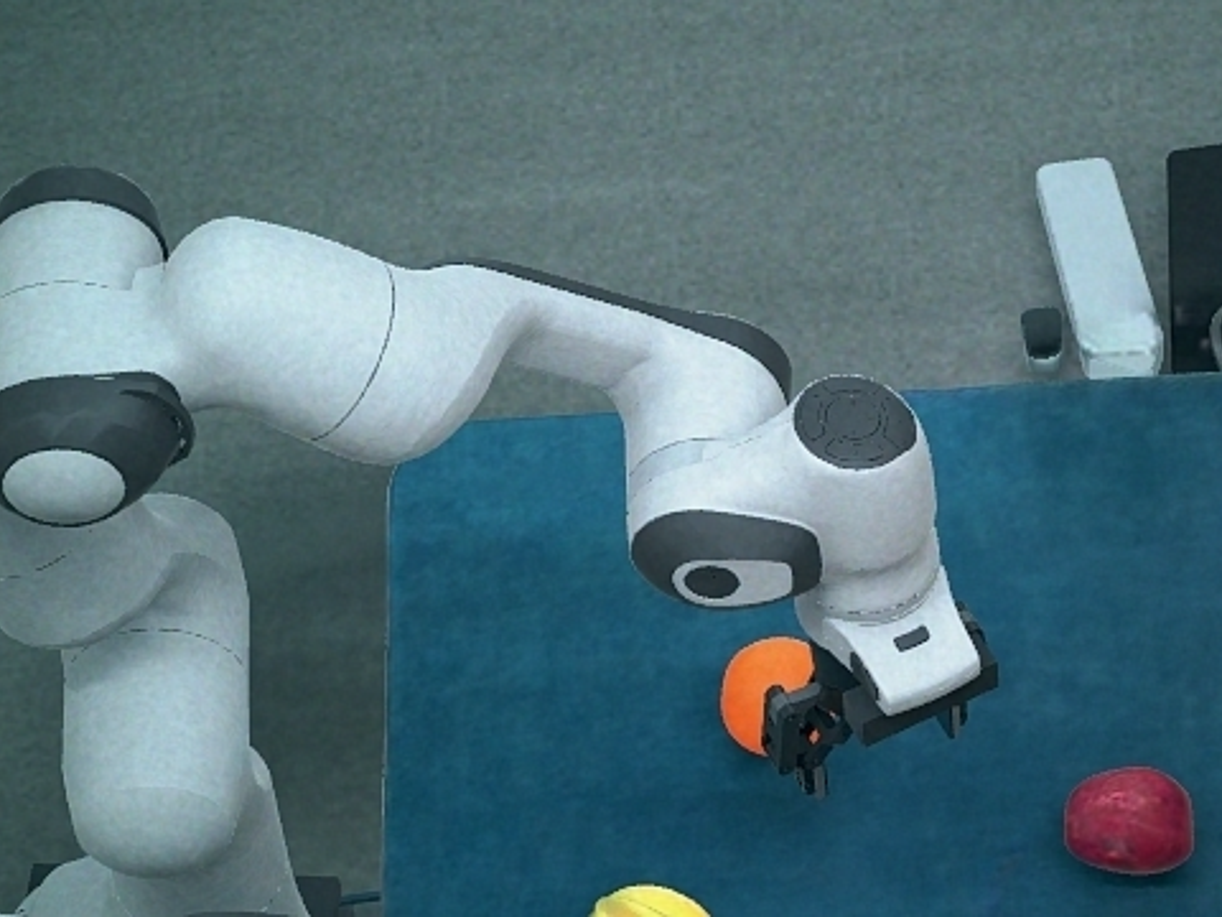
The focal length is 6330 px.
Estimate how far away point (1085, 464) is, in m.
4.296
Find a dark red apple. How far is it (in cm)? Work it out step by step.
Position in the image: (1113, 829)
Endpoints: (1064, 820), (1190, 820)
Apparent size = 1190 − 1064 = 126 px
True size ≈ 8.1 cm
Distance from the camera = focal length × true size ÷ apparent size = 6330 × 8.1 ÷ 126 = 406.9 cm
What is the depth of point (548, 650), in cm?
422.7
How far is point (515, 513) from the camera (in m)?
4.301
